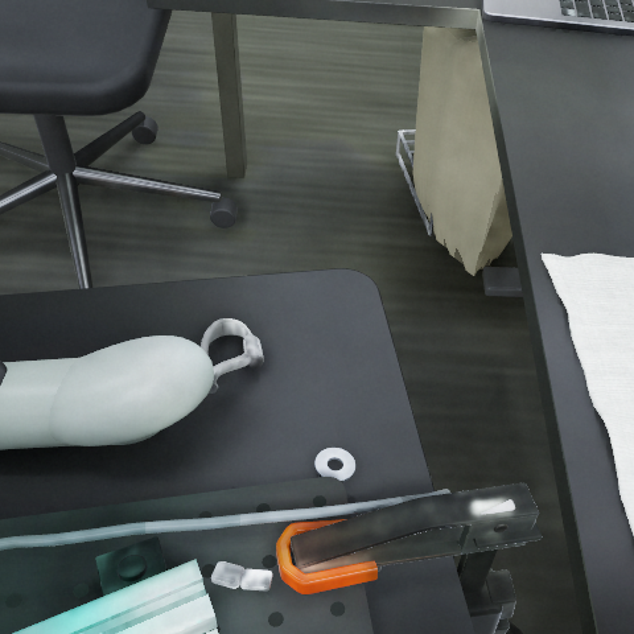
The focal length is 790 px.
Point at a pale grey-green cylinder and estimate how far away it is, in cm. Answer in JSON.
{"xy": [89, 408], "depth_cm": 34.1}
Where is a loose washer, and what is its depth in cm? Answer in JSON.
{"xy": [333, 453], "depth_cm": 38.8}
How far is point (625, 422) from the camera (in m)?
0.516
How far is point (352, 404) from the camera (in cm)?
41.3
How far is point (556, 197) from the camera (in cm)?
68.4
